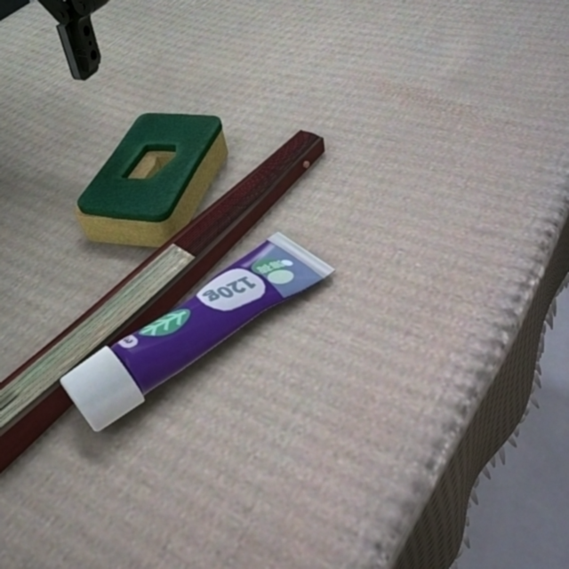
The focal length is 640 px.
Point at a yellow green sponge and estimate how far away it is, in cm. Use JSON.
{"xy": [170, 193], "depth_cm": 41.1}
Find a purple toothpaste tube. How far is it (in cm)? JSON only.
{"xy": [296, 266], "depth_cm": 38.6}
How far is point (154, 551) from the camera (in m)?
0.295
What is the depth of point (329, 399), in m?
0.334
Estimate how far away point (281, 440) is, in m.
0.323
